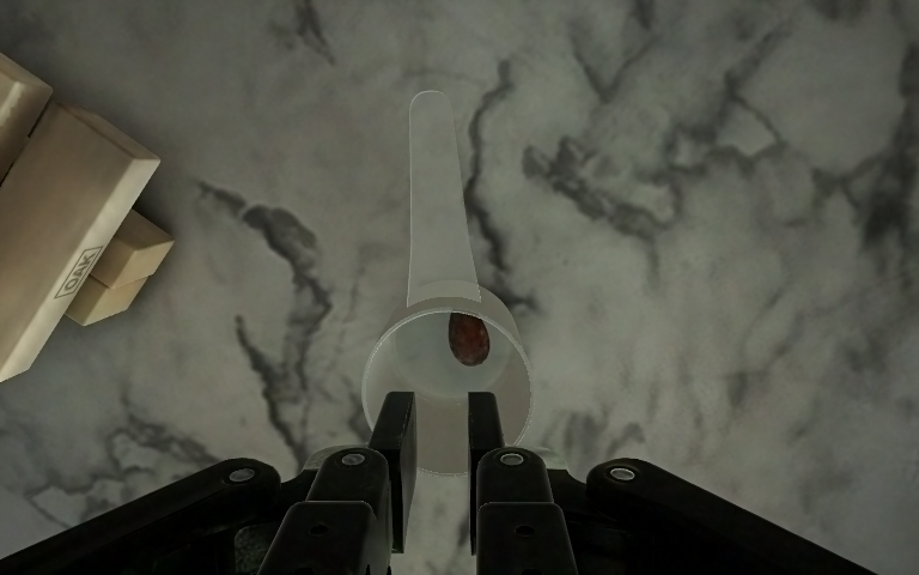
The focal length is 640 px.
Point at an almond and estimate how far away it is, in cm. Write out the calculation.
Position in the image: (461, 338)
Opposite edges: (449, 339), (489, 339)
Size in pixels = 489 - 449 = 40 px
Physical size ≈ 1.3 cm
Depth = focal length * physical size / size in pixels = 640 * 1.3 / 40 = 20.8 cm
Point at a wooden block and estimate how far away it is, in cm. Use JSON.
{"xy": [84, 303], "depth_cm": 18.5}
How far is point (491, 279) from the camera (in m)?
0.209
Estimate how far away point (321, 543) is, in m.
0.079
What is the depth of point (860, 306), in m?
0.209
